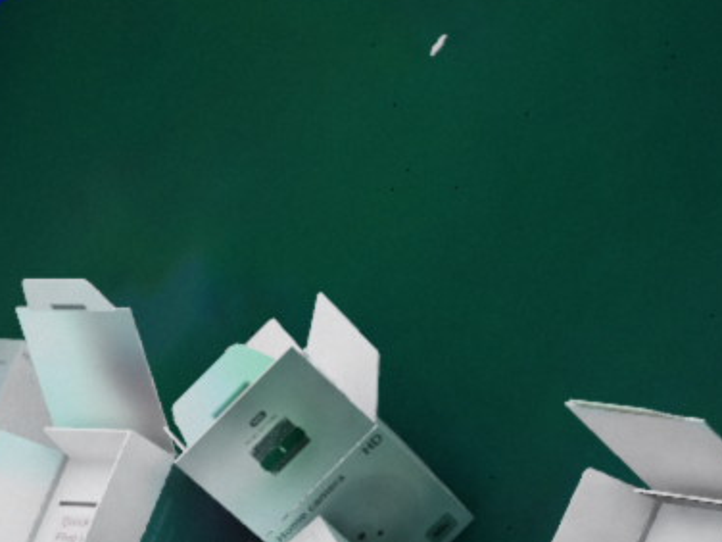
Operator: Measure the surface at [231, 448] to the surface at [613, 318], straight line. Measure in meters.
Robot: ~0.26 m
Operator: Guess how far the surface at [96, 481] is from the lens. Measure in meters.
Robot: ~2.49 m
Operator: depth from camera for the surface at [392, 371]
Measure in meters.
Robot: ~2.55 m
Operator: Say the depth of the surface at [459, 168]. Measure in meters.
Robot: ~2.61 m
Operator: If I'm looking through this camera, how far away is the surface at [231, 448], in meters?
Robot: ~2.34 m
